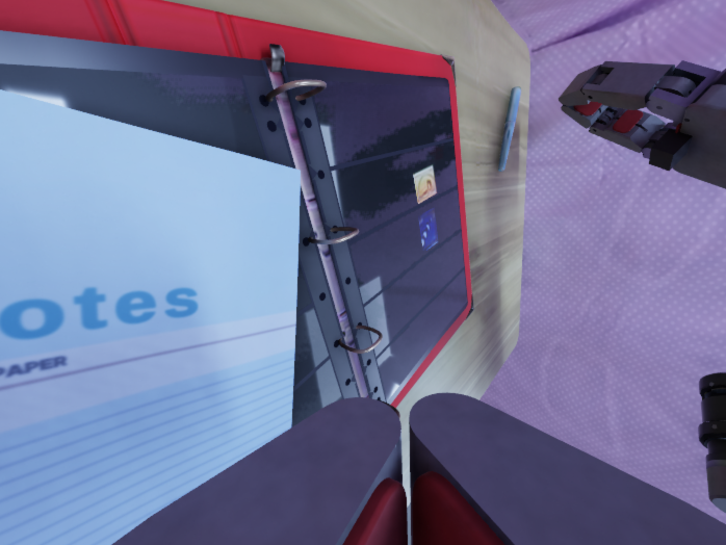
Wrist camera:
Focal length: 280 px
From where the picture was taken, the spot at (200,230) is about 12.9 centimetres away.
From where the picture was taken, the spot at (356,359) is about 23.0 centimetres away.
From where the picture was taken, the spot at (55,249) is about 9.9 centimetres away.
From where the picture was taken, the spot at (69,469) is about 10.9 centimetres away.
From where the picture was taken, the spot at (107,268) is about 10.9 centimetres away.
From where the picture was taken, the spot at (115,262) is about 11.1 centimetres away.
